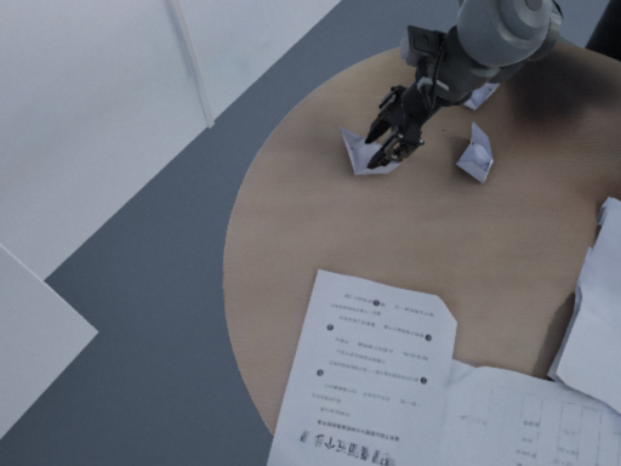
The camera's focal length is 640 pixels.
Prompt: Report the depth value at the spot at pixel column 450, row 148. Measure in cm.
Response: 100.3

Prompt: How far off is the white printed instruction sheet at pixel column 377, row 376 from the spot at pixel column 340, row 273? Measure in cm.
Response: 15.6

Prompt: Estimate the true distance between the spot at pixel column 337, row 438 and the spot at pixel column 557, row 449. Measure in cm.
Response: 27.6

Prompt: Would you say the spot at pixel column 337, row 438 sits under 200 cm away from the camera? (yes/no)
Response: yes

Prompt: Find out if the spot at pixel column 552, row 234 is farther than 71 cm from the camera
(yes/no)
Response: yes

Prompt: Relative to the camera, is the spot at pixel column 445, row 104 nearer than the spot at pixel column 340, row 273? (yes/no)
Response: yes

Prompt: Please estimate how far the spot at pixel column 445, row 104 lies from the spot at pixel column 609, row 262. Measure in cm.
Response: 34.4

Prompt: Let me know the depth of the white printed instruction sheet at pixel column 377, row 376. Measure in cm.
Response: 85.5

